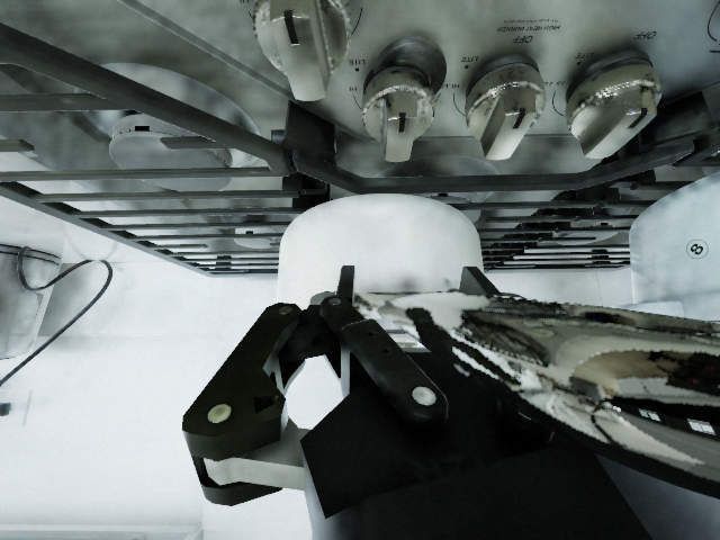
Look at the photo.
Which direction, left or right, aligns the end effector with the spot at pixel 641,142? Format: JSON
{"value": "right"}
Is 8cm more than the distance from the fingertips to the stove knob at 497,106? Format: JSON
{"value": false}
Which side of the fingers is the spot at pixel 605,138 on, and how far over, in cm? Format: JSON Use signs: + is right.
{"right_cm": 11.3}
Must the jaws be moved left so they line up with the spot at pixel 176,163? Format: JSON
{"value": true}
How far forward of the tool tip is the spot at pixel 641,142, along the tool axis, in cm? Format: JSON
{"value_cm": 6.4}
Based on the wrist camera, what up or down move of the end effector aligns it with the spot at pixel 176,163, in cm? Format: JSON Use signs: + is down.
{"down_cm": -5.0}
In the tool frame, where vertically is the spot at pixel 641,142 compared with the gripper's line of pointing, in cm? Format: JSON Positive means down.
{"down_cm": -6.8}
Which vertical way does the arm shift, in its camera's picture, to aim straight at the spot at pixel 605,138? Format: JSON
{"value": "up"}
